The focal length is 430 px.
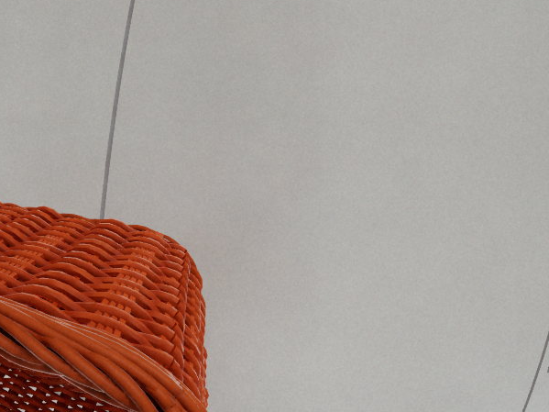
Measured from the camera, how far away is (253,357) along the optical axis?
332 millimetres

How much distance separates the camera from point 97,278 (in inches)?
4.97

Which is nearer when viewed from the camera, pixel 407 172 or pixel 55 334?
pixel 55 334

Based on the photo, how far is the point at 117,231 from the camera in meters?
0.16

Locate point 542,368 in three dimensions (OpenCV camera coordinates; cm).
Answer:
(24.4, 14.0, 31.1)

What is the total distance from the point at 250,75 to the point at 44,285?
0.25 meters

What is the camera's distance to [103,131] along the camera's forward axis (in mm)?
336

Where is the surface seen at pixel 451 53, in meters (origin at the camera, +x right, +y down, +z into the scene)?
(0.145, -0.120, 0.309)

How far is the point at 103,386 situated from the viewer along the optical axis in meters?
0.08

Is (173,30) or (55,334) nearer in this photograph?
(55,334)

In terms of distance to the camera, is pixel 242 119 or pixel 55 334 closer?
pixel 55 334

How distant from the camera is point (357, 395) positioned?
0.33 m

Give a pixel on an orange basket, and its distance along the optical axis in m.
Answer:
(6, 272), 0.115 m

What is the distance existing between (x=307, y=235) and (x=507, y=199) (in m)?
0.17

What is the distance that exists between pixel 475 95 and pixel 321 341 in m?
0.23

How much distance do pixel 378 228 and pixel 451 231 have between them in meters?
0.06

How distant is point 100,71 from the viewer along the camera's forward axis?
334mm

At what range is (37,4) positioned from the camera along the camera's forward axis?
13.27 inches
